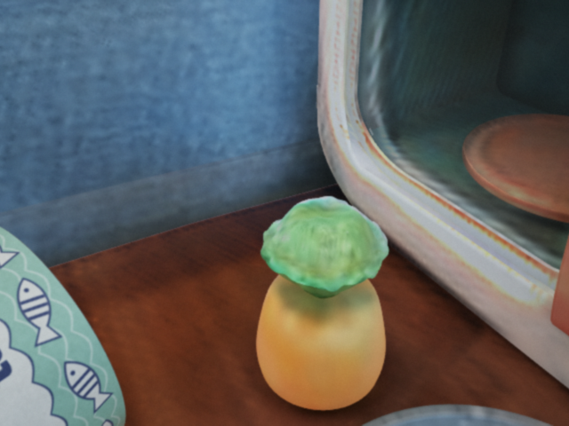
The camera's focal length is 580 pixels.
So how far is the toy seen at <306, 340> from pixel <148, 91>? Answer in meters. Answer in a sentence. Between the toy seen at <306, 340> and pixel <148, 91>, the distance is 0.159 meters.
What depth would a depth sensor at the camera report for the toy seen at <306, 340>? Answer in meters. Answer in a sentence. In this image, the depth of the toy seen at <306, 340> is roughly 0.155 meters.
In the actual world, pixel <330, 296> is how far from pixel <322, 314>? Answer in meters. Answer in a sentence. The estimated distance from pixel <322, 314> to pixel <330, 296> is 0.005 meters.
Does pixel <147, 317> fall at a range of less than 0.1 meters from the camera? no
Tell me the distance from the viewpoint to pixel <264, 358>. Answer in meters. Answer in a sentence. Along the camera's viewing axis, pixel <264, 358> is 0.168 meters out.
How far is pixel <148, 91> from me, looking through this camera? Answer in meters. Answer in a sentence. Relative to the camera, pixel <148, 91> sits at a depth of 0.268 meters.
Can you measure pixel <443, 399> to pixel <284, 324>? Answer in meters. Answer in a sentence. A straight line from pixel <443, 399> to pixel <284, 324> would be 0.055 meters long.
